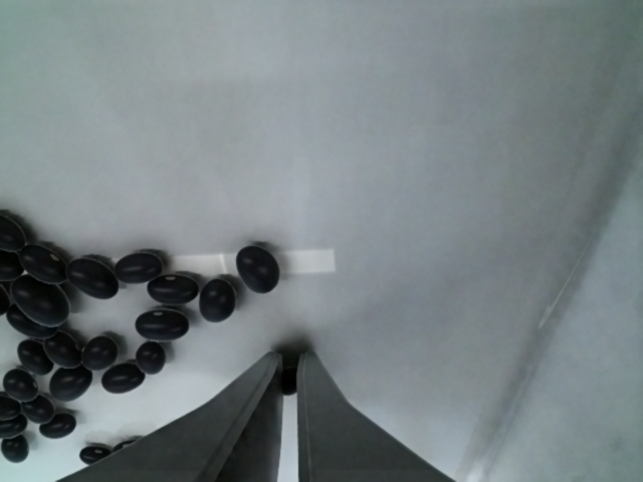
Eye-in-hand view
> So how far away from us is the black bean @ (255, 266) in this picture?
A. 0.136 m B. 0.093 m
B
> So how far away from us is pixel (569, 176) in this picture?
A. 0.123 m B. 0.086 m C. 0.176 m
B
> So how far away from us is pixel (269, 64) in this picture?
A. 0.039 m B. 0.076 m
B
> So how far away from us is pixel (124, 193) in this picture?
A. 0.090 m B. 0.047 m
A
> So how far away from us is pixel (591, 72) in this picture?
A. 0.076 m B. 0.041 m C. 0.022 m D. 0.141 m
A
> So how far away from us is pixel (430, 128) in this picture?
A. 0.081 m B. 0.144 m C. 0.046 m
A
